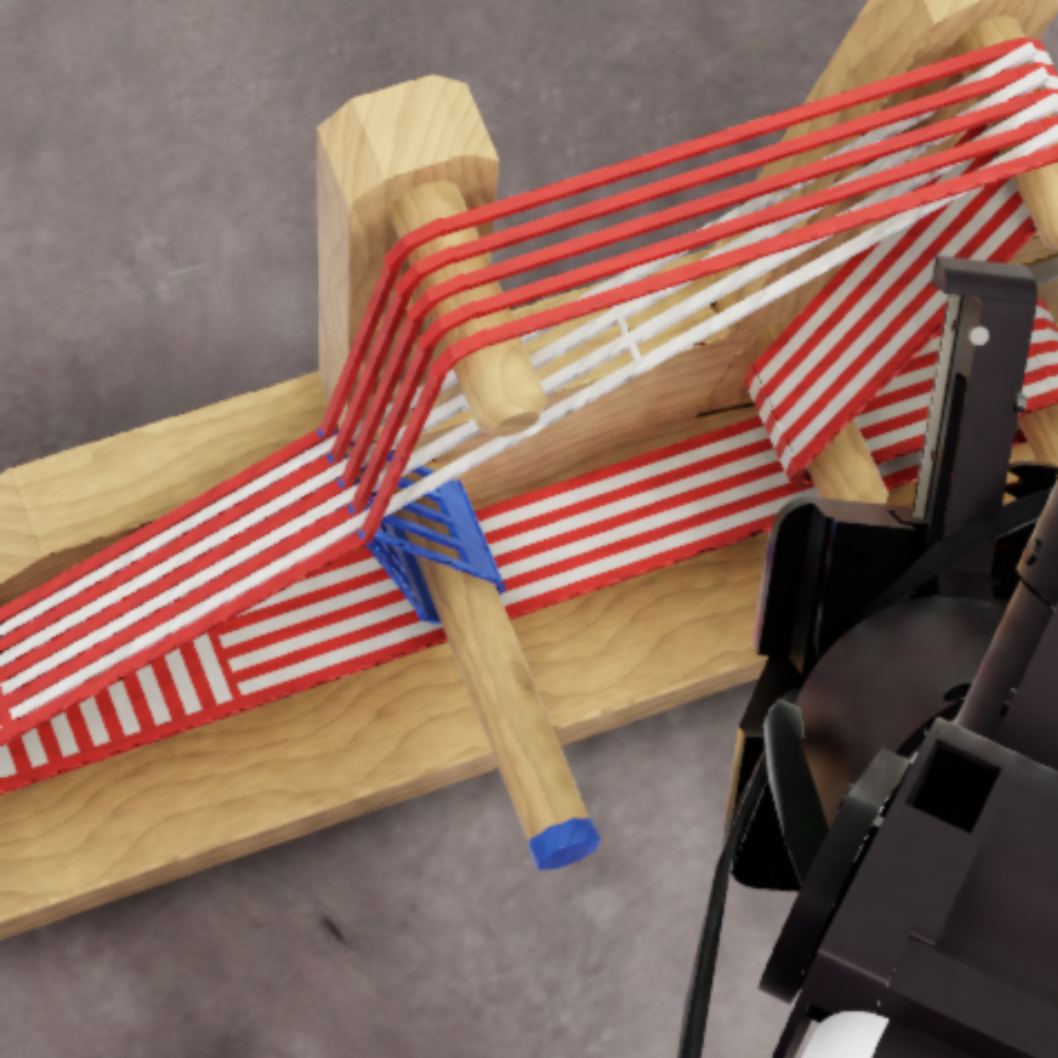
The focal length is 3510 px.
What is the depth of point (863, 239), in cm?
68.1
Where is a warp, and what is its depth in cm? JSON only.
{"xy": [112, 678], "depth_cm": 72.4}
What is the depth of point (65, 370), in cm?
84.5
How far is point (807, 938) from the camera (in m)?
0.482
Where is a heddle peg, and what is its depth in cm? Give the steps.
Pixel: (562, 845)
Edges: (479, 715), (538, 691)
Size in pixels = √((538 - 479)² + (715 - 691)²) = 64 px
Actual size ≈ 1.4 cm
Distance from the camera = focal length · actual size / size in pixels = 3510 · 1.4 / 64 = 76.8 cm
